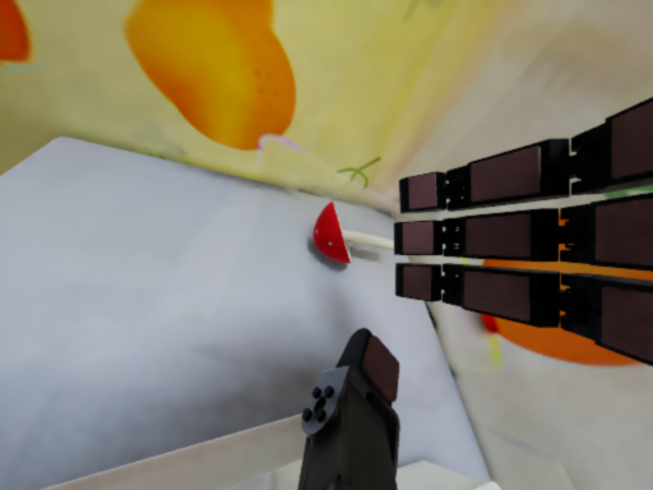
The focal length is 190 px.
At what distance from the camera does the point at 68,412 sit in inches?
5.62

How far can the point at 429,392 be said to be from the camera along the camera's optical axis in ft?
0.822

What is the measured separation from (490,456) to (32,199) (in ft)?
1.974

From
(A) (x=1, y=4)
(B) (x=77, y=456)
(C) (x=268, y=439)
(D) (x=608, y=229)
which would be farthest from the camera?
(A) (x=1, y=4)

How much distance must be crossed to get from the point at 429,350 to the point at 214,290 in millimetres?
313

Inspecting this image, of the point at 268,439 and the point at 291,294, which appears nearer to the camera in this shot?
the point at 268,439

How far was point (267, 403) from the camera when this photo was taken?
186 mm

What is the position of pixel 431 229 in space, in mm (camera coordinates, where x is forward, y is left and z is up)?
(135, -75, 11)

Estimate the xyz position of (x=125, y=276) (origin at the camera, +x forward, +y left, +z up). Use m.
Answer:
(0.202, 0.214, -0.033)

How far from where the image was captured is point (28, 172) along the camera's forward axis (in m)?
0.224

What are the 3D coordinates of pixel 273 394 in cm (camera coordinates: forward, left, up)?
(19.2, 5.4, -15.2)

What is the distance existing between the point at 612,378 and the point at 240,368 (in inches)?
12.85

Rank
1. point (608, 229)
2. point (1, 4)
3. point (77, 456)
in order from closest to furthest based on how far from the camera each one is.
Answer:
point (608, 229)
point (77, 456)
point (1, 4)

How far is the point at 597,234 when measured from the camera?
8.0 cm

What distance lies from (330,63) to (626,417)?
0.420 metres

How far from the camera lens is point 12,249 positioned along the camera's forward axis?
0.596ft

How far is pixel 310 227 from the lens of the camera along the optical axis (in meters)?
0.339

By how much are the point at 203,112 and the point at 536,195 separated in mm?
339

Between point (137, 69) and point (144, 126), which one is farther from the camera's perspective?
point (144, 126)

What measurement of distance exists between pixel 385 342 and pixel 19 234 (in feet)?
1.398

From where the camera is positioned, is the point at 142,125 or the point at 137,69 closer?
the point at 137,69

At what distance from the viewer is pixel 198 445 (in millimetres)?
91

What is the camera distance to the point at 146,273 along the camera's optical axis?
0.210m
